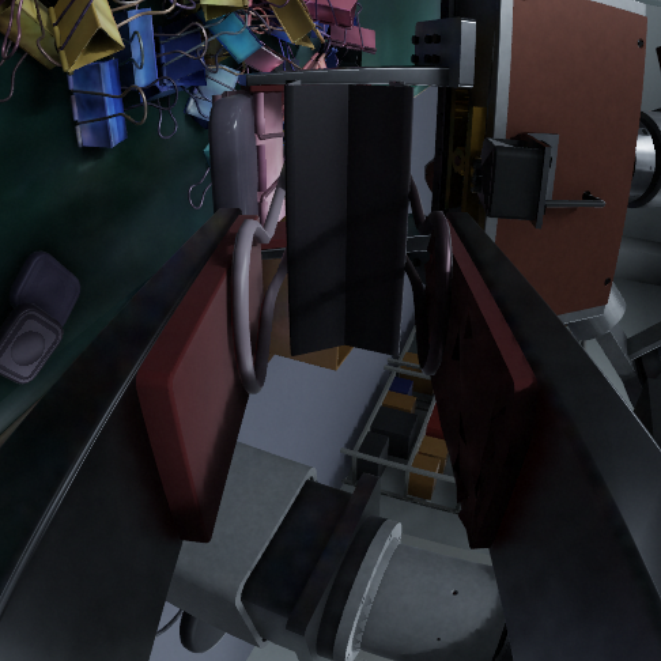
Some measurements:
Tell me the distance from the viewpoint to the blue binder clip at (99,131). Report lengths in centimeters.
26.9 cm
Tell me the distance from the viewpoint to point (264,63). Report lengths in centimeters.
41.6 cm
Tell me the distance from the viewpoint to the black binder clip at (329,143). Report lengths in centimeters.
8.4 cm
Tell me the distance from the viewpoint to point (386,101). Report lengths in centimeters.
7.9 cm
Tell me the distance from the viewpoint to point (60,27). Report lengths in centimeters.
20.5 cm
Tell me the distance from the viewpoint to point (584,29). Report lengths in centimeters.
15.6 cm
